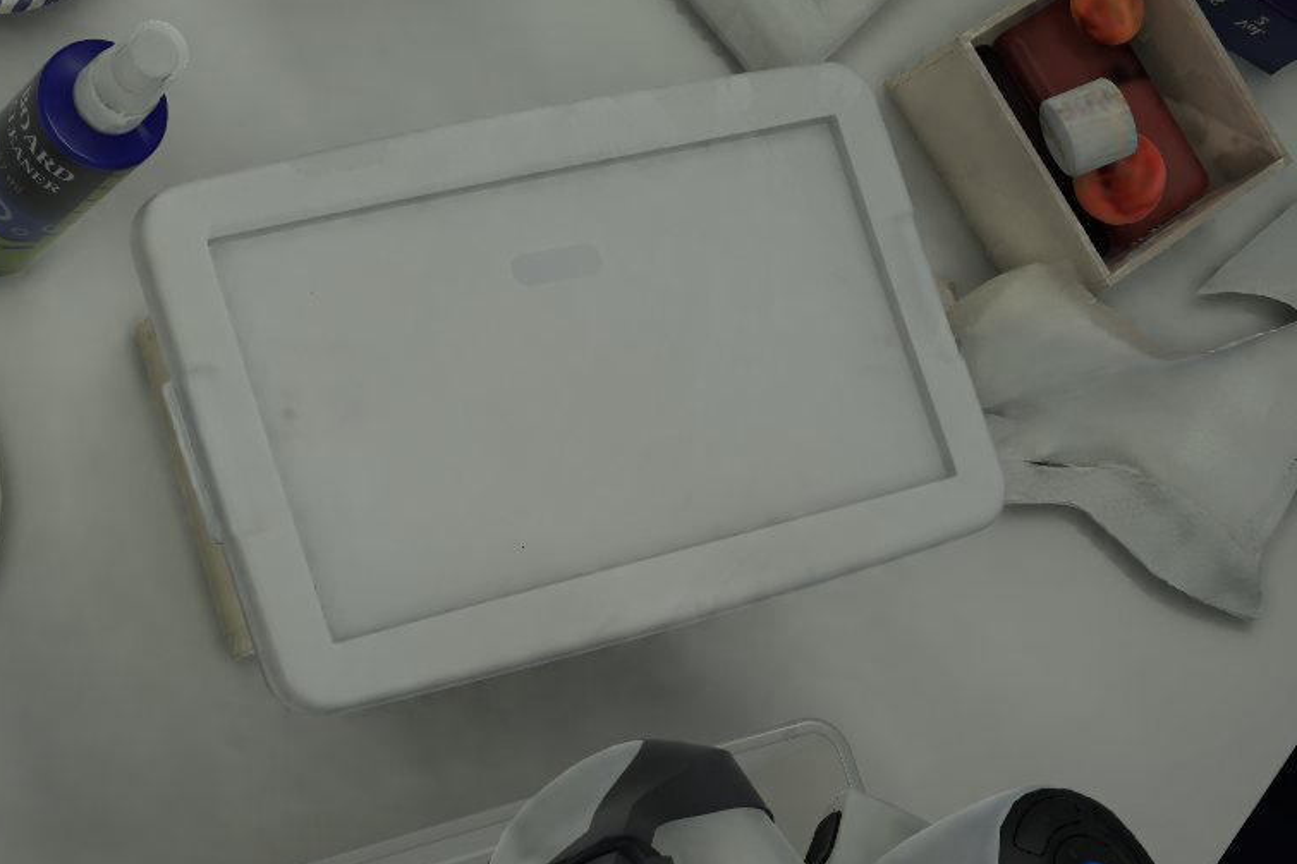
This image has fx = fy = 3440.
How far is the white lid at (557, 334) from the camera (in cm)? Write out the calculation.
Physical size ≈ 20.6 cm
Edges: (500, 113), (636, 638)
Size in pixels = √((636 - 500)² + (638 - 113)²) = 542 px
Depth = focal length · physical size / size in pixels = 3440 · 20.6 / 542 = 130.7 cm
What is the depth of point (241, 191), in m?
1.250
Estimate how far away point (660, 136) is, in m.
1.337
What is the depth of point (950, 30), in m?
1.608
